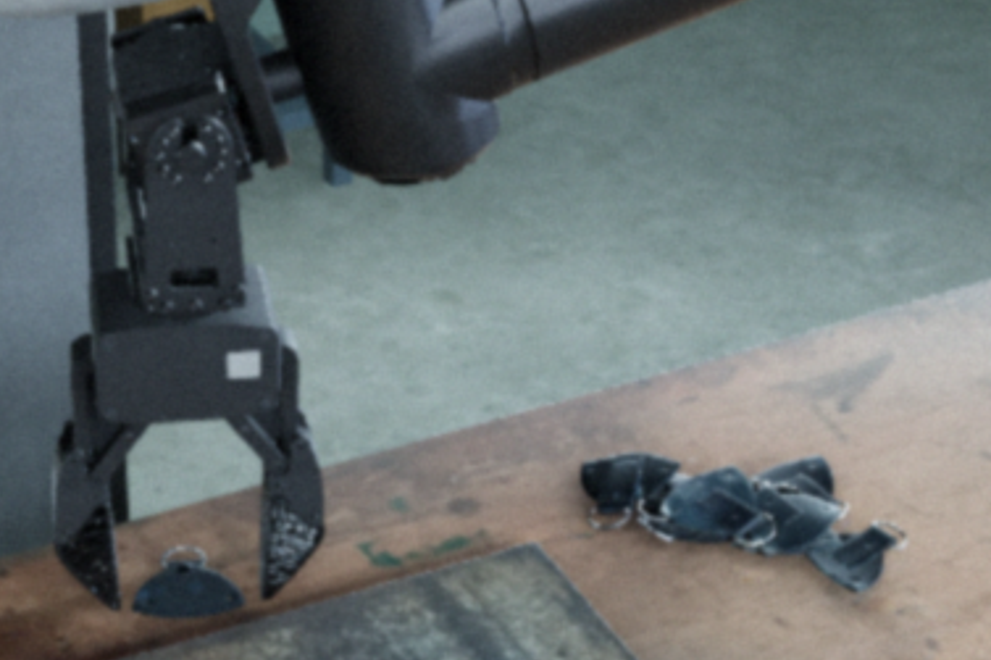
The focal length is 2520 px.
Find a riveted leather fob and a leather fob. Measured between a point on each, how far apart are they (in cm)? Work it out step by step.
Riveted leather fob: at (174, 582), depth ≈ 119.7 cm
Leather fob: at (603, 482), depth ≈ 127.5 cm
Gap in the image plane ≈ 21.5 cm
Depth gap = 127.5 − 119.7 = 7.8 cm
Distance = √(gap in the image plane² + depth gap²) = √(21.5² + 7.8²) = 22.9 cm
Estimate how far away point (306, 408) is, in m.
2.778
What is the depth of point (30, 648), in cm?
115.9
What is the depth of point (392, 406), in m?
2.788
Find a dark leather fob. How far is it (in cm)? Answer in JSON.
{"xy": [847, 571], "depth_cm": 122.3}
